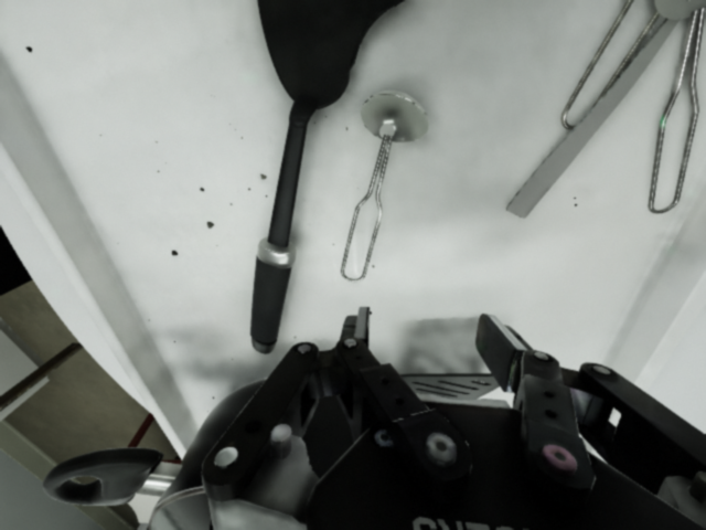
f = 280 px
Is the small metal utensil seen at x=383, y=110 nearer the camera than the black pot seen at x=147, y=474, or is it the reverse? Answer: small metal utensil
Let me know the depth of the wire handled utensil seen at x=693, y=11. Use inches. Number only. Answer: 5.2
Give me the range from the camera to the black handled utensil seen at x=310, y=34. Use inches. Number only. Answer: 5.8
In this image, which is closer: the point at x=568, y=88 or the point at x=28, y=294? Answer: point at x=568, y=88
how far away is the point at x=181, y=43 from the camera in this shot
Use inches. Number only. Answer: 6.2
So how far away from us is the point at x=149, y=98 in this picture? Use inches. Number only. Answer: 6.8
